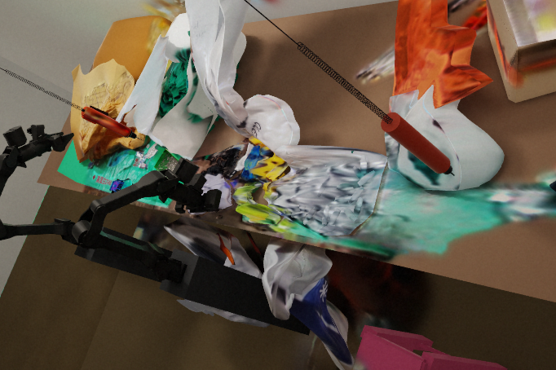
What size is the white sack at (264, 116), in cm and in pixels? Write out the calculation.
Physical span: about 21.1 cm
Opposite edges: (243, 102), (299, 140)
Apparent span = sqrt((299 - 243)^2 + (140 - 102)^2) = 68 px
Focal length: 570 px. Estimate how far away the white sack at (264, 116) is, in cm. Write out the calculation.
Distance from the camera = focal length * physical span / apparent span = 570 * 21.1 / 68 = 176.9 cm
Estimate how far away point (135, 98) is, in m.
2.015
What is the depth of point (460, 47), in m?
1.359
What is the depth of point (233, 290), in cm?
196.1
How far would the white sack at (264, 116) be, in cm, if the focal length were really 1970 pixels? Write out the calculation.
Distance from the camera = focal length * physical span / apparent span = 1970 * 21.1 / 68 = 611.3 cm
